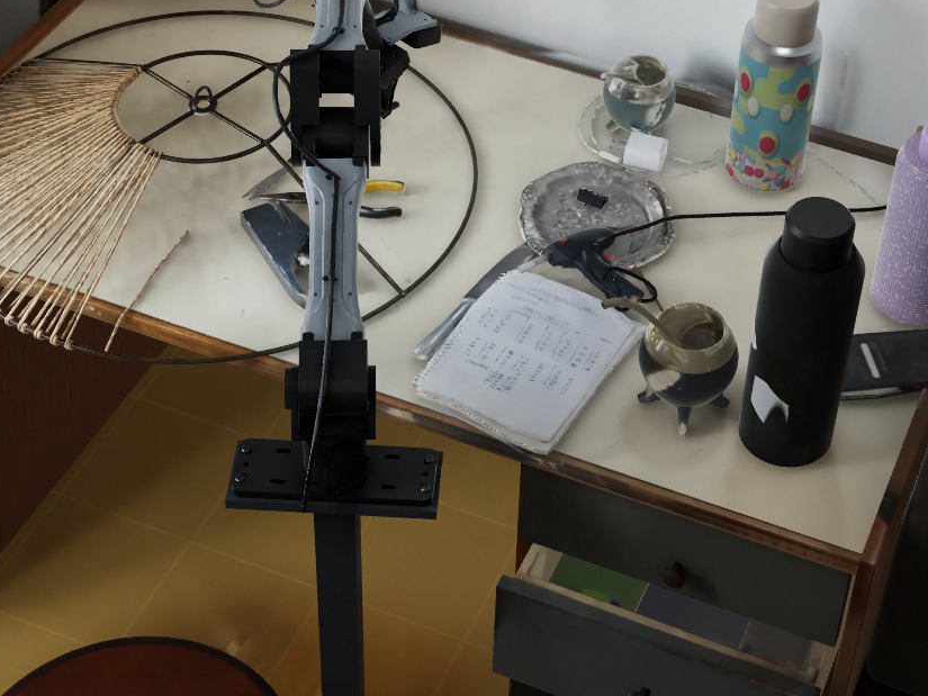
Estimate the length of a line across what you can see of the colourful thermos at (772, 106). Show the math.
Real span ≈ 9.3 cm
Endpoints: (733, 100), (811, 112)
Span in the image = √((811 - 733)² + (112 - 100)²) = 79 px
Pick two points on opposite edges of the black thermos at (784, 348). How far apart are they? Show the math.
Real span ≈ 9.9 cm
Endpoints: (750, 343), (847, 359)
Span in the image = √((847 - 750)² + (359 - 343)²) = 98 px
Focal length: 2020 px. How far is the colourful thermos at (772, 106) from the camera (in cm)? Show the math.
Distance = focal length × real span / span in the image = 2020 × 9.3 / 79 = 237.8 cm
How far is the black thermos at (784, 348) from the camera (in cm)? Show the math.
Distance = focal length × real span / span in the image = 2020 × 9.9 / 98 = 204.1 cm
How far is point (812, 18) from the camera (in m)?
2.29
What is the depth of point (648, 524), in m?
2.10
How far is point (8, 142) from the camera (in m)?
2.34
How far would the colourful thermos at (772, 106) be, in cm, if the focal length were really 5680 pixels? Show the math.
Distance = focal length × real span / span in the image = 5680 × 9.3 / 79 = 668.7 cm
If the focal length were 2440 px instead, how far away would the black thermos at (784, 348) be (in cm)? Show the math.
Distance = focal length × real span / span in the image = 2440 × 9.9 / 98 = 246.5 cm
